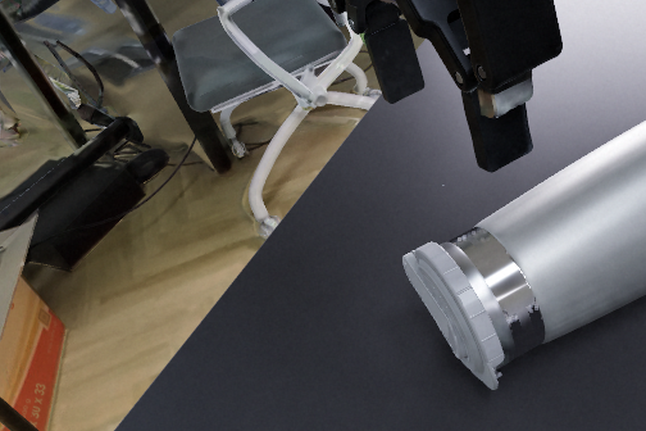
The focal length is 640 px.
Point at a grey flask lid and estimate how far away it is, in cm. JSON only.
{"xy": [440, 293], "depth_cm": 34.5}
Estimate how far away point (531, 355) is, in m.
0.39
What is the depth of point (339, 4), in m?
0.31
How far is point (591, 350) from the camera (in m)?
0.38
